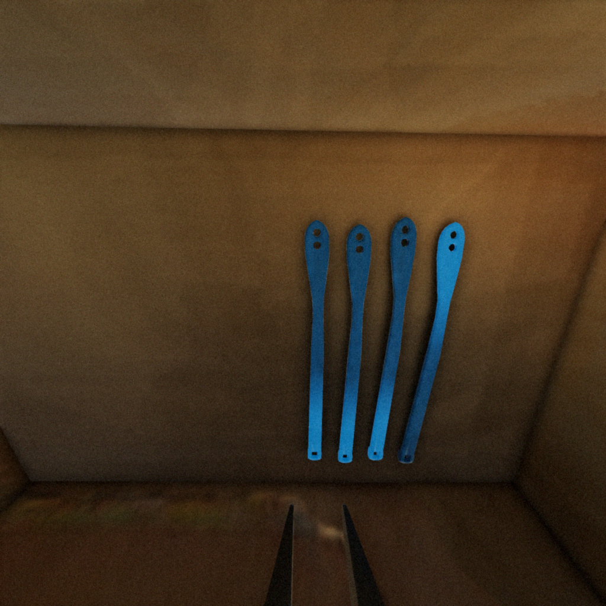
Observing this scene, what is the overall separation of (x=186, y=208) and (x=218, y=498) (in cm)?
17.5

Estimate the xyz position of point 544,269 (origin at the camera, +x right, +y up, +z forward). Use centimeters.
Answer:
(11.3, 1.6, 11.2)

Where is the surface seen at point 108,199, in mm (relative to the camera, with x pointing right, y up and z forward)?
(-84, 45, 103)

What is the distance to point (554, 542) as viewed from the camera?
12.9 cm

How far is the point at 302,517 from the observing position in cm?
14.3

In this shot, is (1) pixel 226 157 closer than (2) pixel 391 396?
Yes

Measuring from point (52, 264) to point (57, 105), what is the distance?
0.235 feet

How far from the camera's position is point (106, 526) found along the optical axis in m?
0.142

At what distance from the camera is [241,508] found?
0.487 feet

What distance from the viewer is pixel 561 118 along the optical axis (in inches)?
3.08

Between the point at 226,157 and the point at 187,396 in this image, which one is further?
the point at 187,396

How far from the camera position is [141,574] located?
0.403 feet

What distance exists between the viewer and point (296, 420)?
0.143m

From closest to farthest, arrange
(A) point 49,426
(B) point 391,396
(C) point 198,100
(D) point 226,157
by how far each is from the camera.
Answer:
(C) point 198,100, (D) point 226,157, (B) point 391,396, (A) point 49,426

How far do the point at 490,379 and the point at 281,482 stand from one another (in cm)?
14.6

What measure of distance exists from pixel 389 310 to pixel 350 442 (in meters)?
0.083

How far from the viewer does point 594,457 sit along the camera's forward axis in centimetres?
11.1
